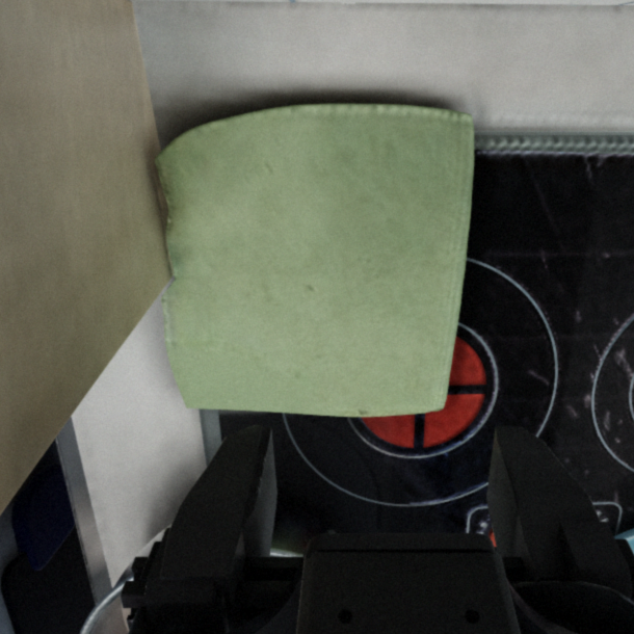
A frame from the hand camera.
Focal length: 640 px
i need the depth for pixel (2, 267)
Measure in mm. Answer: The range from the camera to pixel (2, 267) is 106 millimetres.
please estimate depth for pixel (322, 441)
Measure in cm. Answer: Pixel (322, 441) sits 25.0 centimetres from the camera.
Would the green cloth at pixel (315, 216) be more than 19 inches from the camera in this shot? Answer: no
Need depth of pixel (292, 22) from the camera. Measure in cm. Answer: Pixel (292, 22) appears at a camera distance of 20.3 centimetres.
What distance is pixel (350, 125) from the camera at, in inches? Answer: In camera coordinates, pixel (350, 125) has a depth of 8.0 inches.
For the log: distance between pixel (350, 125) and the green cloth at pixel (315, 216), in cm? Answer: The segment joining pixel (350, 125) and the green cloth at pixel (315, 216) has a length of 3.0 centimetres.
